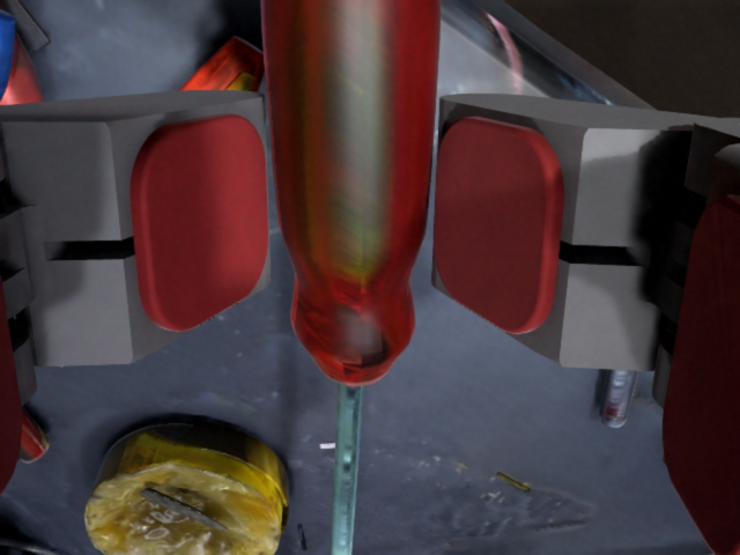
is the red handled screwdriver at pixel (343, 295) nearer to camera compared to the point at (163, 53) Yep.
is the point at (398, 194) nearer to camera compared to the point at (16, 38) Yep.
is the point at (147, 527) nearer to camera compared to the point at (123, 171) Nope.
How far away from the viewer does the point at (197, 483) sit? Around 26.2 cm.
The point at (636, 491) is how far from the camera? Around 29.9 cm.
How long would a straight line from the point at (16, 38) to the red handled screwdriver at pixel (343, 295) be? Around 10.7 cm.
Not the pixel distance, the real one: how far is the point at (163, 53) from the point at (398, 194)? Around 9.7 cm.
